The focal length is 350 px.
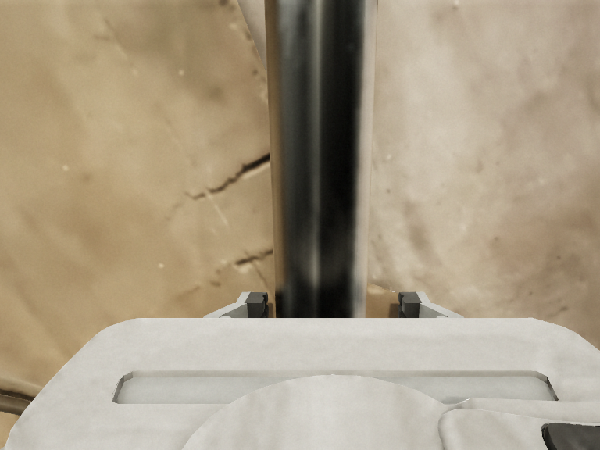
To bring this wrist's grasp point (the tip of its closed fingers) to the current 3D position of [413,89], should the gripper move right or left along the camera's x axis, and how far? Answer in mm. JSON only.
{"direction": "right", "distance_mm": 49}

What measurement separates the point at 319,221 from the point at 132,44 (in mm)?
146

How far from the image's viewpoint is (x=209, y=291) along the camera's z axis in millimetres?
238

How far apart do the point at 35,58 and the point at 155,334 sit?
174 millimetres

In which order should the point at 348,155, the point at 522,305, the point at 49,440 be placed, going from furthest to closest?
1. the point at 522,305
2. the point at 348,155
3. the point at 49,440

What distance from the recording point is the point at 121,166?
0.221 m

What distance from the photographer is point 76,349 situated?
0.258 metres

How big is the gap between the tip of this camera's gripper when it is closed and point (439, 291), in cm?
8.4

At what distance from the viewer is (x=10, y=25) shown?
20.5 centimetres

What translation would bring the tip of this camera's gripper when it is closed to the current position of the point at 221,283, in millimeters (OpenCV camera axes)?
(-72, -8, 27)

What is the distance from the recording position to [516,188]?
0.216m

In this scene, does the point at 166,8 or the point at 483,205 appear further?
the point at 483,205

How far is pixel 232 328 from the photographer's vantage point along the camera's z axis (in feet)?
0.491

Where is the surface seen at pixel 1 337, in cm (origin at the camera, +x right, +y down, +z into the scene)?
(-20.4, 7.8, 26.0)

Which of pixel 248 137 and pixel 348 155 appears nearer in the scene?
pixel 348 155

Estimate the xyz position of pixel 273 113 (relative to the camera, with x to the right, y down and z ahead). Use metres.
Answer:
(-0.012, -0.052, 0.166)

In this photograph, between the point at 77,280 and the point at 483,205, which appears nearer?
the point at 483,205

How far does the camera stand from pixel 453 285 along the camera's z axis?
0.774 feet

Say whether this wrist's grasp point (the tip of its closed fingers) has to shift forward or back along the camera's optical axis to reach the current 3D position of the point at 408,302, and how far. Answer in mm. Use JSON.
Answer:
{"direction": "back", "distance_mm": 24}

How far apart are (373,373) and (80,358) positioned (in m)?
0.107

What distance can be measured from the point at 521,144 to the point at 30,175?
0.997 feet

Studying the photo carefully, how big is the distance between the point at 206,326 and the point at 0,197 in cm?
17.5

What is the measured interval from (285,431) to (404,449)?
0.022 m

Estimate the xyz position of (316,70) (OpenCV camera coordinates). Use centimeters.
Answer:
(0.7, -6.5, 14.8)

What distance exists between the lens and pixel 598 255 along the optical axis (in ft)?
0.732

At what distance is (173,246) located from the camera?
23.2cm

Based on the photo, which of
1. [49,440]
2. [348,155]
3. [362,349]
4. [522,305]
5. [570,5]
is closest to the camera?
[49,440]
